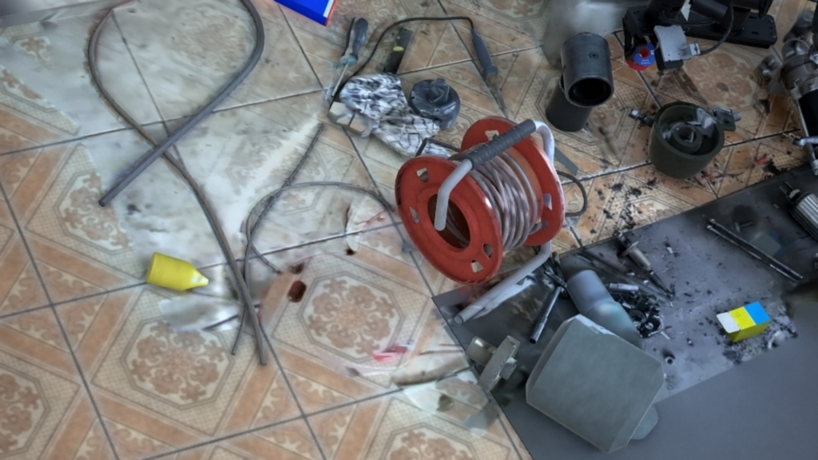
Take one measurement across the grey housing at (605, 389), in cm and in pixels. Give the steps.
Real size ≈ 18.3 cm
Edge pixels: (543, 352), (645, 413)
Apparent size = √((645 − 543)² + (413 − 352)²) = 119 px
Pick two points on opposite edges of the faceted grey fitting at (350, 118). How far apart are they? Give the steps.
Real size ≈ 7.9 cm
Edge pixels: (330, 109), (371, 129)
Apparent size = √((371 − 330)² + (129 − 109)²) = 46 px
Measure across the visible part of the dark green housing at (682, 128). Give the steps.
Real size ≈ 13.9 cm
Edge pixels: (675, 178), (686, 102)
Apparent size = √((686 − 675)² + (178 − 102)²) = 77 px
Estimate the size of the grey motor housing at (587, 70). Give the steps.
Real size ≈ 13.2 cm
Edge pixels: (583, 31), (591, 107)
Apparent size = √((591 − 583)² + (107 − 31)²) = 76 px
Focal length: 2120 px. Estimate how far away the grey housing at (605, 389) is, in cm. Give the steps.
Depth = focal length × real size ÷ apparent size = 2120 × 18.3 ÷ 119 = 326.0 cm
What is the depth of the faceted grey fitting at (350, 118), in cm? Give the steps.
Depth = focal length × real size ÷ apparent size = 2120 × 7.9 ÷ 46 = 364.1 cm
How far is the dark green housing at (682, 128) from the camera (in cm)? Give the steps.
Depth = focal length × real size ÷ apparent size = 2120 × 13.9 ÷ 77 = 382.7 cm
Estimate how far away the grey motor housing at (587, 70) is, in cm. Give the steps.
Depth = focal length × real size ÷ apparent size = 2120 × 13.2 ÷ 76 = 368.2 cm
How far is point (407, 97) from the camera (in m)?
3.707
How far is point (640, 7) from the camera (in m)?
3.754
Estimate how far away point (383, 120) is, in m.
3.653
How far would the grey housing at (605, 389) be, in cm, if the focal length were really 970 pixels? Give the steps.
Depth = focal length × real size ÷ apparent size = 970 × 18.3 ÷ 119 = 149.2 cm
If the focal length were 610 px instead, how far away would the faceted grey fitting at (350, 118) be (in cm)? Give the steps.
Depth = focal length × real size ÷ apparent size = 610 × 7.9 ÷ 46 = 104.8 cm
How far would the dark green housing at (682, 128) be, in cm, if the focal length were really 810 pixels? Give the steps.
Depth = focal length × real size ÷ apparent size = 810 × 13.9 ÷ 77 = 146.2 cm
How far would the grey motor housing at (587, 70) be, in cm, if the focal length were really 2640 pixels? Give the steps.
Depth = focal length × real size ÷ apparent size = 2640 × 13.2 ÷ 76 = 458.5 cm
